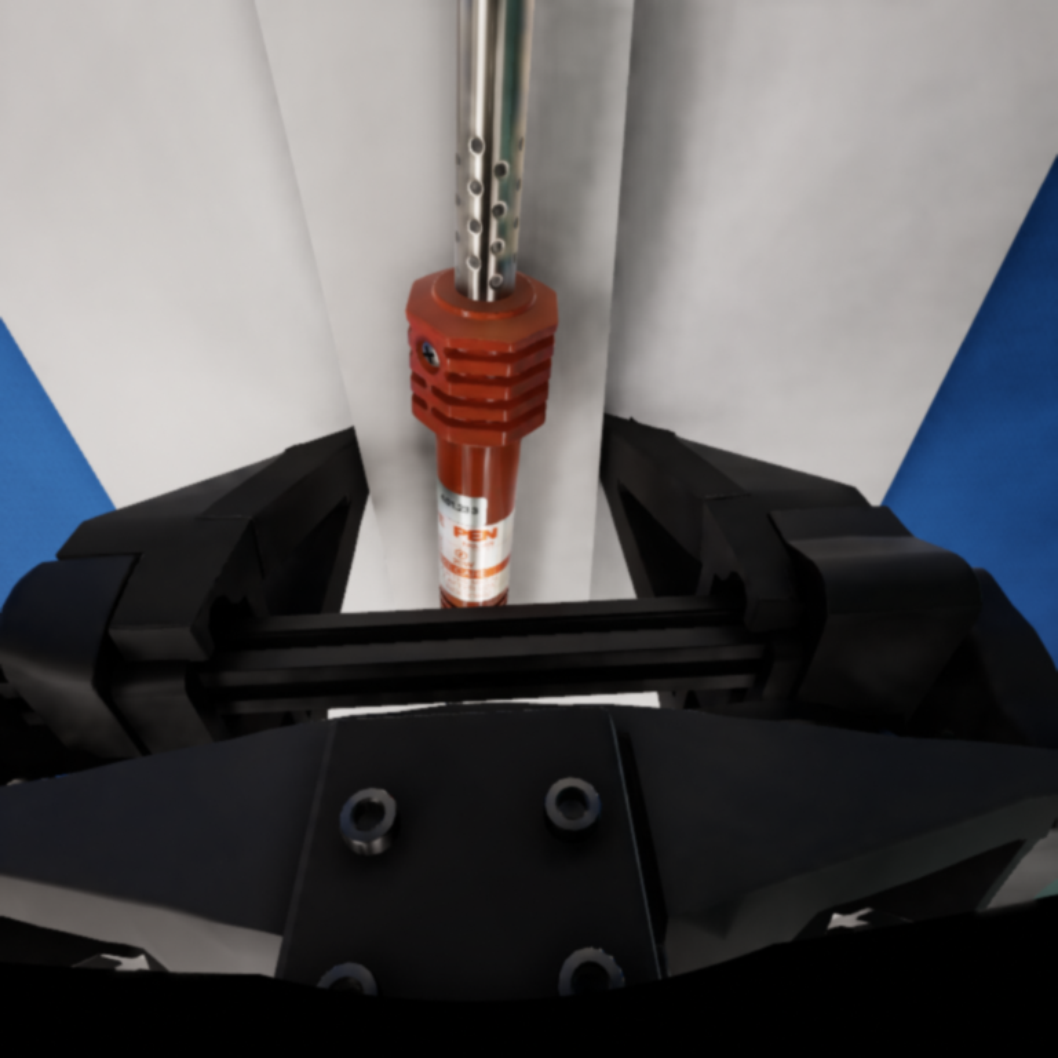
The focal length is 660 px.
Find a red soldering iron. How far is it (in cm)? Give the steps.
Position in the image: (498, 367)
Edges: (406, 307), (556, 297)
Apparent size = sqrt((556 - 406)**2 + (307 - 297)**2) = 150 px
True size ~ 2.5 cm
Distance = focal length * true size / apparent size = 660 * 2.5 / 150 = 11.0 cm
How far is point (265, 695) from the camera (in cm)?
9.3
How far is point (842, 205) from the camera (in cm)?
13.5
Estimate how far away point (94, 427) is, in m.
0.165
